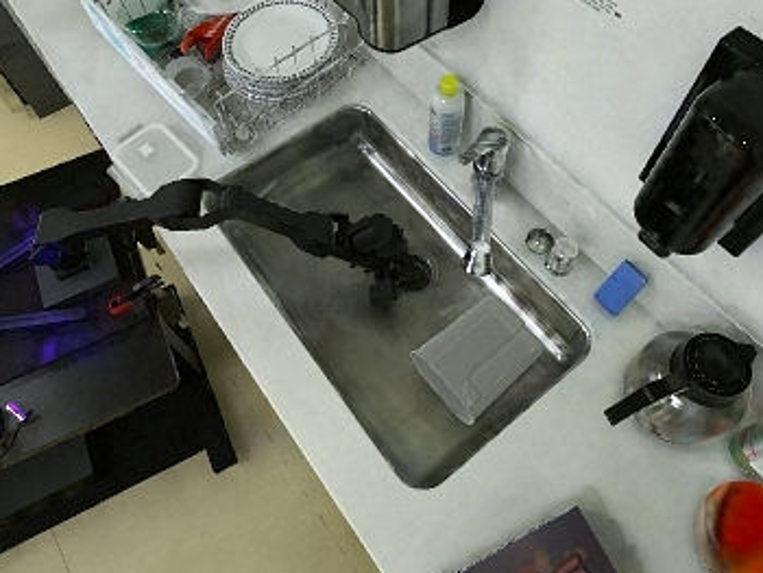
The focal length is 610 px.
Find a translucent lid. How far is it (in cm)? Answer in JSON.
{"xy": [166, 153], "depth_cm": 131.4}
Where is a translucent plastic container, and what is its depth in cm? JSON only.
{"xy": [480, 354], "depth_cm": 112.5}
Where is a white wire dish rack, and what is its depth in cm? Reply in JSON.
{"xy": [219, 142], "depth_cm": 122.1}
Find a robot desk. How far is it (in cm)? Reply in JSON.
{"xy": [136, 393], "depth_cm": 110.0}
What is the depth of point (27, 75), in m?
2.319
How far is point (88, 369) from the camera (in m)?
1.126
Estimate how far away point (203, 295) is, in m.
1.146
